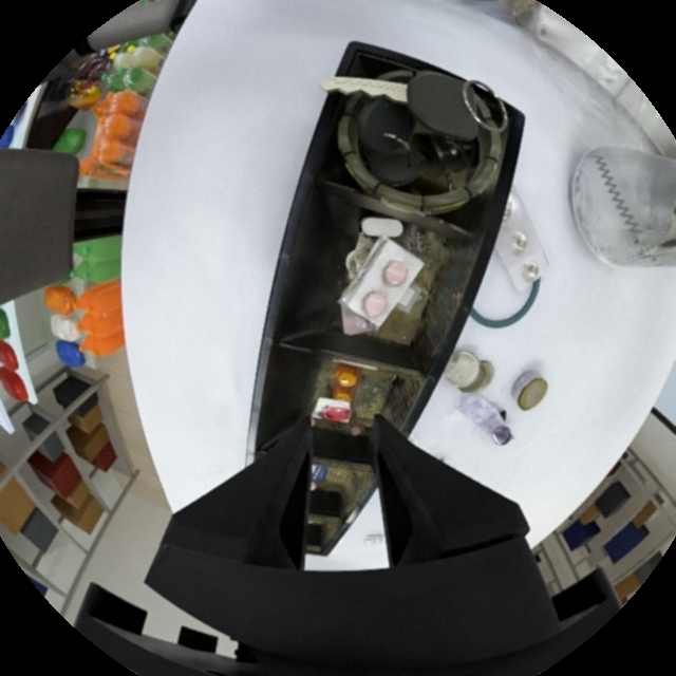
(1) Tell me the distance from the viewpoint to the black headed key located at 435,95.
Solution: 6.0cm, roughly.
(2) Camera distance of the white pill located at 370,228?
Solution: 11.8cm.
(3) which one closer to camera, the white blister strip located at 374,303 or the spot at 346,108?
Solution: The spot at 346,108, I think.
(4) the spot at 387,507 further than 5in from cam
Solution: No
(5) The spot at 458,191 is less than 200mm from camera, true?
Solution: Yes
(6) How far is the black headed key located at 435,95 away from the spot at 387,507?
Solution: I'd say 14.5cm.
